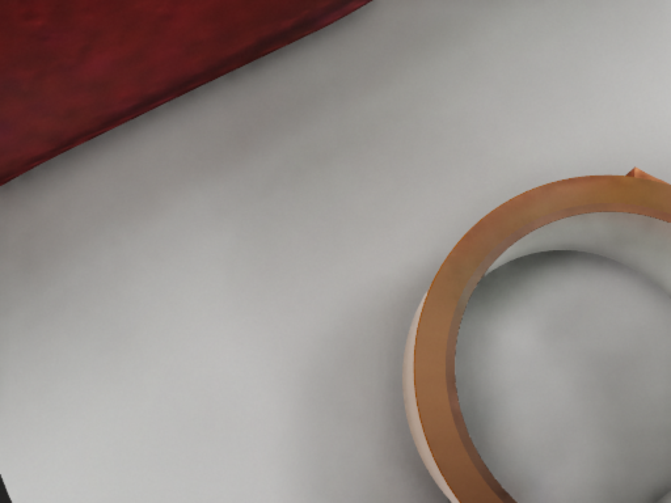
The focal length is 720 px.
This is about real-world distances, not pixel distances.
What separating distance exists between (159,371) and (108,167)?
0.065m

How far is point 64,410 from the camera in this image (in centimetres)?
20.4

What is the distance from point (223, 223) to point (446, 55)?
0.286 feet

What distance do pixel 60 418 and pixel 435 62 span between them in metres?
0.154

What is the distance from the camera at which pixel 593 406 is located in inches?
7.91

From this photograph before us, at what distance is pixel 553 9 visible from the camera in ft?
0.752

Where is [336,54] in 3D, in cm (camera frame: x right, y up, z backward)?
(0.0, 6.2, -22.8)

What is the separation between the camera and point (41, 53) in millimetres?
172

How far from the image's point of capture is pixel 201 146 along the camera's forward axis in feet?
0.727

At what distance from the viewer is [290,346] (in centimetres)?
20.7

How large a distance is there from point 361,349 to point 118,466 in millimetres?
75

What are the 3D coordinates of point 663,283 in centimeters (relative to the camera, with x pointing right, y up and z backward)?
(9.2, -0.9, -20.3)

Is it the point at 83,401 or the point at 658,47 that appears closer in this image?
the point at 83,401

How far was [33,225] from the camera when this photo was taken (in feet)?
0.712

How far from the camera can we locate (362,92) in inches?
8.83
